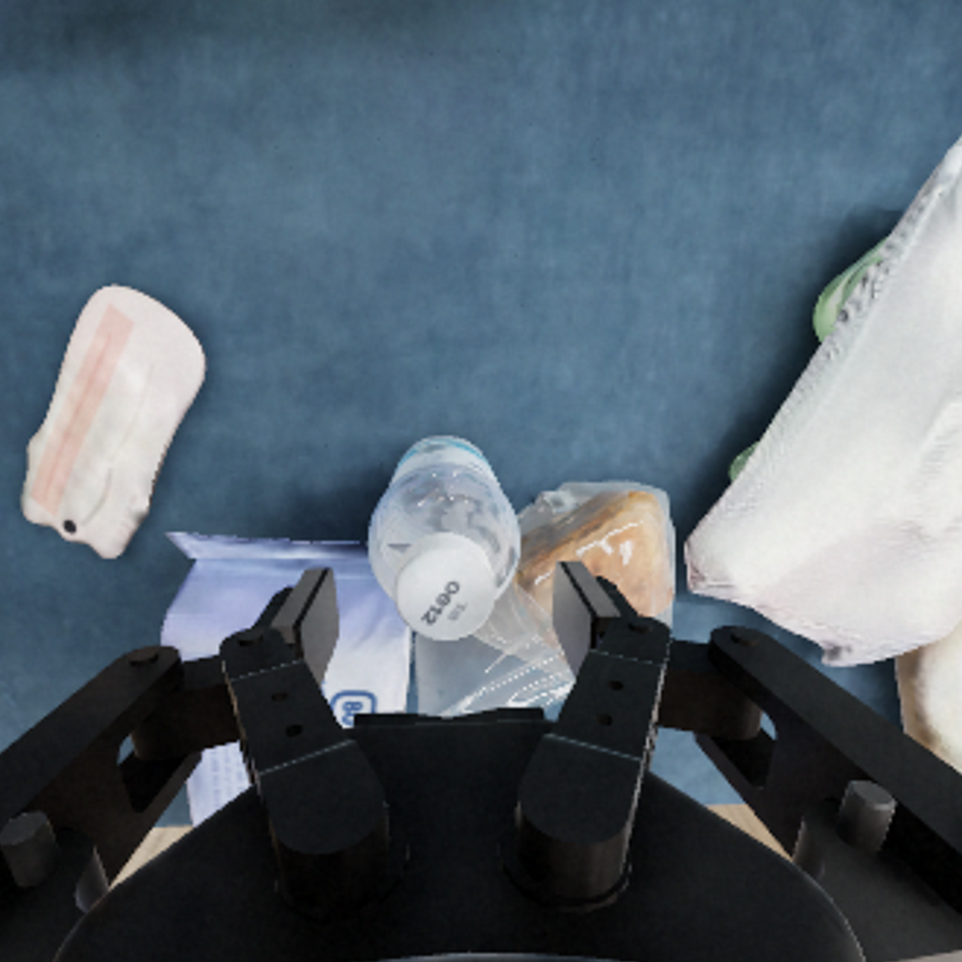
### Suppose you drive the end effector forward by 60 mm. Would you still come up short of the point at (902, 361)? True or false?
True

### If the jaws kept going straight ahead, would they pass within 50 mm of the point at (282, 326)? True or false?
False

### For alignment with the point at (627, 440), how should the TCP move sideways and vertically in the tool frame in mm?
Right 106 mm and up 18 mm

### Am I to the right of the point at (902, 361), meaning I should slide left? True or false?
False

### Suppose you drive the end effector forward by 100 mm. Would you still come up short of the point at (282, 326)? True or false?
True

